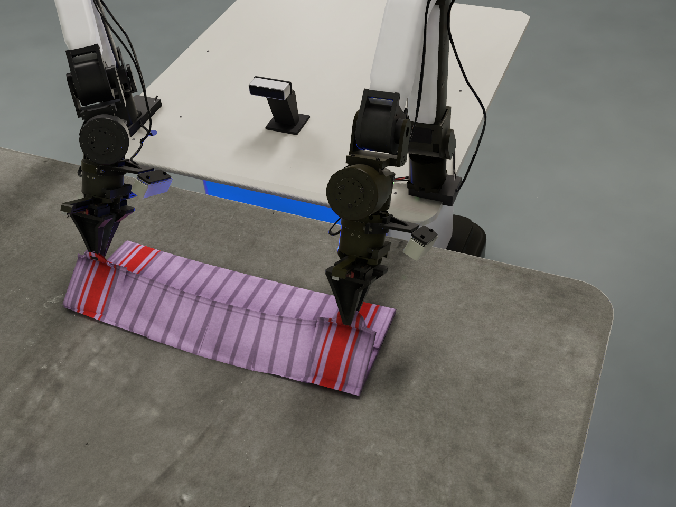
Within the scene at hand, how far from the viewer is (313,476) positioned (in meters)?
0.923

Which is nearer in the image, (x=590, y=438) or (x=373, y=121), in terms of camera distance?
(x=373, y=121)

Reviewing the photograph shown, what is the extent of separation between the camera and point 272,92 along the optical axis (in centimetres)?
135.0

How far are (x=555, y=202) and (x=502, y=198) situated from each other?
160 mm

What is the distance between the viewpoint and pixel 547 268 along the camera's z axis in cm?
221.6

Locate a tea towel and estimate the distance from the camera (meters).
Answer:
[251,335], 1.056 meters

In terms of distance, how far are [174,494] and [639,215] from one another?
1853 mm

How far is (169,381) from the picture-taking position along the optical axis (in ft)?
3.414

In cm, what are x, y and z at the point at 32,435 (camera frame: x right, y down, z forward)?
(-38.4, 22.9, 99.0)

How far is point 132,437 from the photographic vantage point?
97.9 cm

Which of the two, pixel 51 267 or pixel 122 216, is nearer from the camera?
pixel 122 216

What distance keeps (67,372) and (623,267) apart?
5.357 ft

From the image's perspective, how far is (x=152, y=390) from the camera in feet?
3.381

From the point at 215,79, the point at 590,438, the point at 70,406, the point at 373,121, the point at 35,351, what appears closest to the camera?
the point at 373,121

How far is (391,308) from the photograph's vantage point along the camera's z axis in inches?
43.45

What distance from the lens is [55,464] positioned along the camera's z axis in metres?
0.956

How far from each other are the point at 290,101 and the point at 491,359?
2.042 ft

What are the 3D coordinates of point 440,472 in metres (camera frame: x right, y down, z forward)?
(0.120, 0.255, 0.916)
